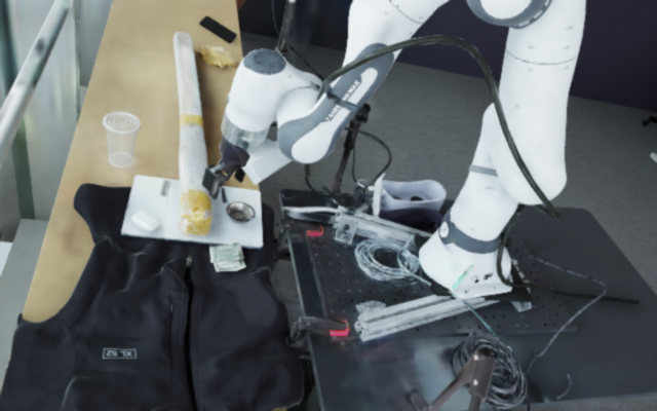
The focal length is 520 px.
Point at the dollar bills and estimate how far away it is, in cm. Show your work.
Location: (227, 254)
Endpoints: (210, 259), (243, 255)
Size in the image = sqrt((243 - 210)^2 + (259 - 255)^2) = 33 px
Real size ≈ 7.0 cm
Distance = focal length * real size / size in the image = 520 * 7.0 / 33 = 110.3 cm
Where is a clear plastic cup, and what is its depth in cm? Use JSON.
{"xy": [116, 150], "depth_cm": 122.0}
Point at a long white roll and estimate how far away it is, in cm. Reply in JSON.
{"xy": [191, 220], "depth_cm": 109.2}
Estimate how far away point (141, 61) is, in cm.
163.4
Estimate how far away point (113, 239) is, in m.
1.063
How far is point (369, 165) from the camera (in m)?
2.818
